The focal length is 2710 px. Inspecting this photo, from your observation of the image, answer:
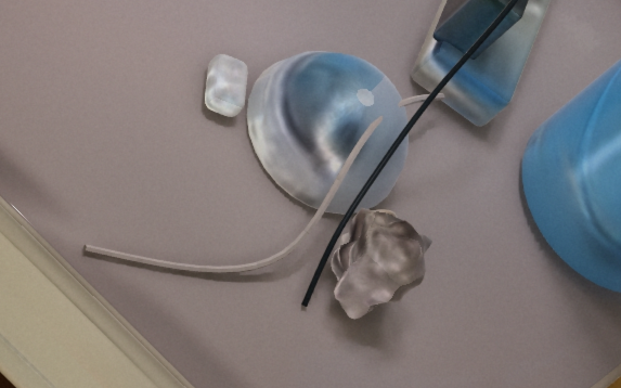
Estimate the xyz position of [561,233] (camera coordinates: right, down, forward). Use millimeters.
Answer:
(160, 25, 1731)

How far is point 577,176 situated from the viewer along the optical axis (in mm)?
1709

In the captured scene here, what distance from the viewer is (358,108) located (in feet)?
5.400

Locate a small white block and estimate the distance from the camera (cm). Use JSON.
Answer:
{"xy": [218, 95], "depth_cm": 164.2}

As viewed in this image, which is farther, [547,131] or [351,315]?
[547,131]

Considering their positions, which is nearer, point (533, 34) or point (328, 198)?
point (328, 198)

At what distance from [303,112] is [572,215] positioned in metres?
0.198

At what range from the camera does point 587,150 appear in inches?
66.92

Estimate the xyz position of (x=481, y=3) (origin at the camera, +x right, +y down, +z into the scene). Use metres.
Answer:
(0.107, -0.119, 1.699)

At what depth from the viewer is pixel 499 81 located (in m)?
1.741

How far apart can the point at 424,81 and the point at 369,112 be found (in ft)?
0.357

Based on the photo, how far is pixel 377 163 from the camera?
1.652 m

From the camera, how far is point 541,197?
5.699 ft

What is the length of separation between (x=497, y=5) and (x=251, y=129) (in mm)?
176

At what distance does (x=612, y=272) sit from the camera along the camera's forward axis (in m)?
1.734

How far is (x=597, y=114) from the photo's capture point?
1696 millimetres

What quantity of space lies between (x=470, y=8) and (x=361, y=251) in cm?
19.0
